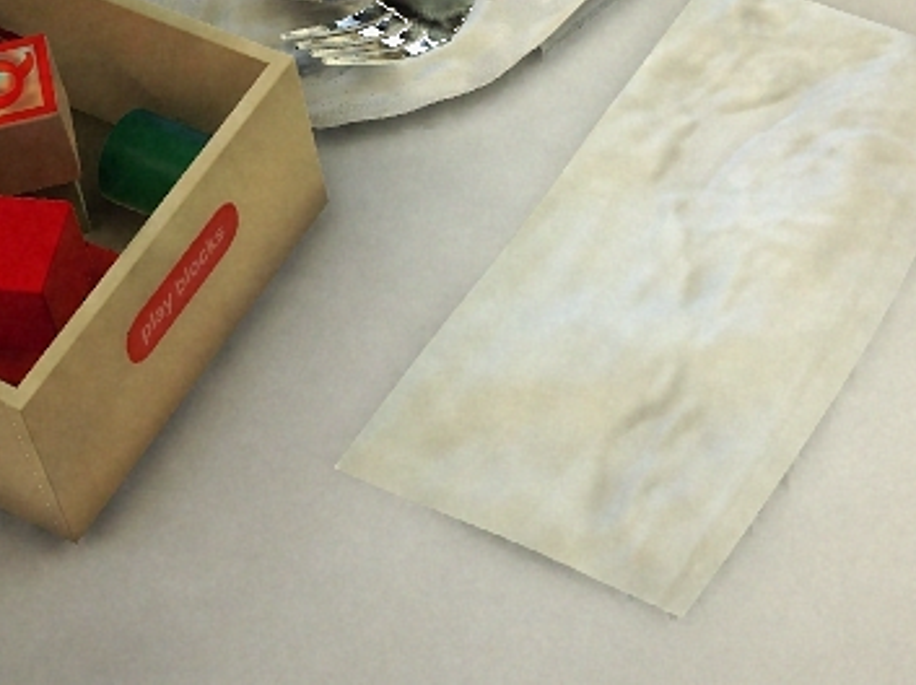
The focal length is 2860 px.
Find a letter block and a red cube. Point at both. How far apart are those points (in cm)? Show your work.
Letter block: at (14, 107), depth ≈ 76.5 cm
Red cube: at (22, 289), depth ≈ 72.9 cm
Offset across the image ≈ 4.9 cm
Depth offset = 76.5 - 72.9 = 3.6 cm
Straight-line distance = sqrt(offset across the image^2 + depth offset^2) = sqrt(4.9^2 + 3.6^2) = 6.1 cm
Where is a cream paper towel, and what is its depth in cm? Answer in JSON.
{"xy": [753, 273], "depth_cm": 79.0}
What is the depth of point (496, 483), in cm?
75.5
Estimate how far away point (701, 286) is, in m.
0.793
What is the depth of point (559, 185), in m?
0.816
